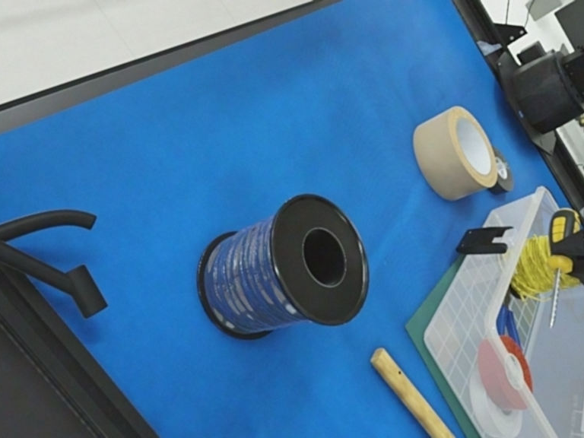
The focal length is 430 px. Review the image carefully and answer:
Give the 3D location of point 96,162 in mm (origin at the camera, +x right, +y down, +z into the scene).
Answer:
(-126, -37, 266)

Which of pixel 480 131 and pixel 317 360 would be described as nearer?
pixel 317 360

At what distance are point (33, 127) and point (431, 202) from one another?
1.459 feet

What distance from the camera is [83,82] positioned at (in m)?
0.279

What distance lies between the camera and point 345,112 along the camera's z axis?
1.578 ft

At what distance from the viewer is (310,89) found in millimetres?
450

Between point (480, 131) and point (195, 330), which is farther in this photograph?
point (480, 131)

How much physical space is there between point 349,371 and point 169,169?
219 mm

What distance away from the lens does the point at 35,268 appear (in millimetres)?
194

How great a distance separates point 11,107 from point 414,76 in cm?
53.7

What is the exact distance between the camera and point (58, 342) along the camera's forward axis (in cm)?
20.8

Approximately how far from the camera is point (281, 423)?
29.9 centimetres

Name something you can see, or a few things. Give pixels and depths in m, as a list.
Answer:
- wooden mallet [427, 414]: 0.387 m
- blue wire spool [248, 280]: 0.254 m
- beige masking tape roll [447, 148]: 0.525 m

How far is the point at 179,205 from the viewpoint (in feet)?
0.978

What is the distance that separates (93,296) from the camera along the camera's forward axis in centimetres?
20.5

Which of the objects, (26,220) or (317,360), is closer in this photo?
(26,220)

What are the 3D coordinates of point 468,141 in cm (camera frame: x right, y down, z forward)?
(23.6, -10.5, 59.7)

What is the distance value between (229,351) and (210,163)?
0.465 feet
